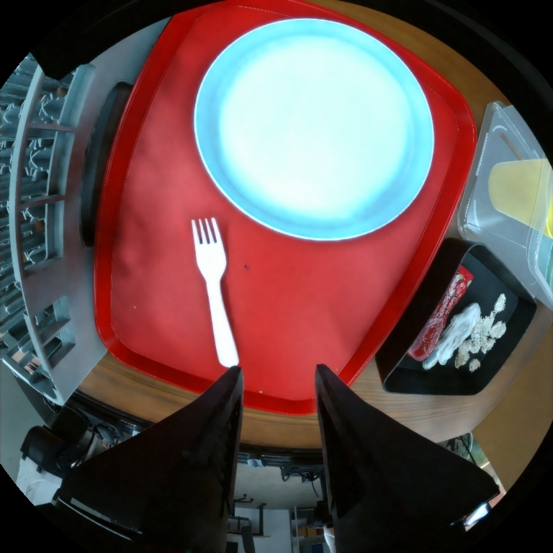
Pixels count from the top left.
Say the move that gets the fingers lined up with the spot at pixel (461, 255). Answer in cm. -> right 16.0; up 3.7
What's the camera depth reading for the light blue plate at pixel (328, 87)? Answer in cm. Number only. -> 13.5
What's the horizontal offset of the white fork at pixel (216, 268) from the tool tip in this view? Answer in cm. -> left 5.3
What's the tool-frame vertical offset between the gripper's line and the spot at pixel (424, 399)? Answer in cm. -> down 22.9
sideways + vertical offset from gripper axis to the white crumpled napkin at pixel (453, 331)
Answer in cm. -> right 21.3; down 6.4
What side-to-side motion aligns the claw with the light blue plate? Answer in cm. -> right 3.9
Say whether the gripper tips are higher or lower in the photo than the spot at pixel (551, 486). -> Higher.
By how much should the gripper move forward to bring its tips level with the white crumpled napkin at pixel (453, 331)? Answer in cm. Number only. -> 10.9
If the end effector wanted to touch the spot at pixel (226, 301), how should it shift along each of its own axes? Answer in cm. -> left 4.8; down 1.9; forward 11.4
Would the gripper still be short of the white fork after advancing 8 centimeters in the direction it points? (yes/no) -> Yes.
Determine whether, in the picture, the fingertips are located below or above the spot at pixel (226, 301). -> Below.
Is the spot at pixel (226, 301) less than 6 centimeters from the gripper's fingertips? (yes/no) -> No.
